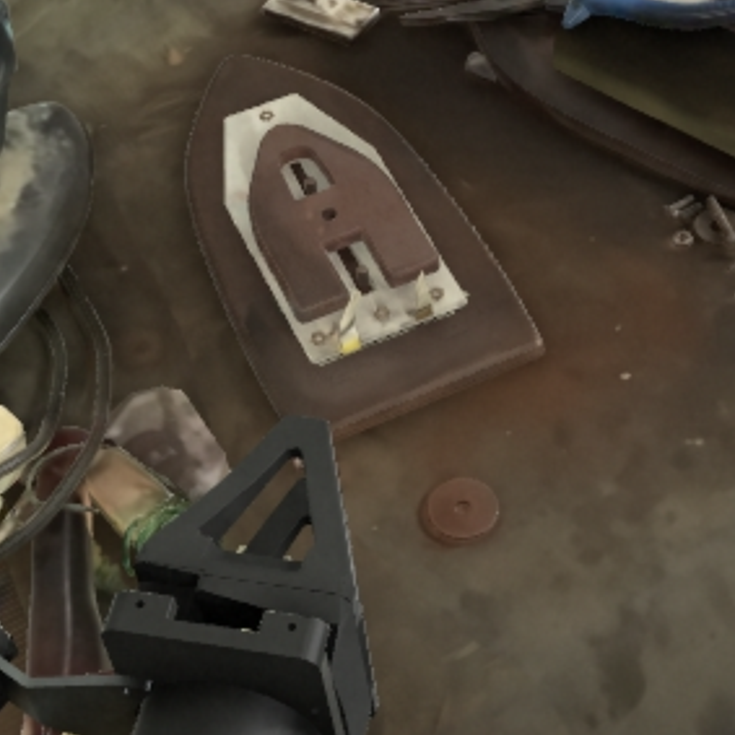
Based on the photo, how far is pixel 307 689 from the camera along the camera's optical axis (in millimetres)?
566

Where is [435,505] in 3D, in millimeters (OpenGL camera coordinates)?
(29, -59, -849)

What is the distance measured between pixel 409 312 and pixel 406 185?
0.081 metres

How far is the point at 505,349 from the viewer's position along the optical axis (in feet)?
2.909

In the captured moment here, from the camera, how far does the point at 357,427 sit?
874mm

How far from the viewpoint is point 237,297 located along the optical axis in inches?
36.19

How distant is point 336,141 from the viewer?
0.959m

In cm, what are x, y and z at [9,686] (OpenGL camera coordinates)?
(-11.0, -9.7, -61.2)

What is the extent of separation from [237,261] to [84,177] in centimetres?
9.5

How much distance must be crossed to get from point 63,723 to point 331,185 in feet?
1.306

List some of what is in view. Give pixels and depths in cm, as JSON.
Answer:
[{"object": "dark olive strip", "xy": [718, 99], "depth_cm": 95.3}, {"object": "brown base plate", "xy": [383, 380], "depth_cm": 88.2}]

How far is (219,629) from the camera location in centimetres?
56.0

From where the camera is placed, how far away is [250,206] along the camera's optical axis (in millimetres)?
938

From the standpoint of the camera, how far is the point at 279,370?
891 millimetres
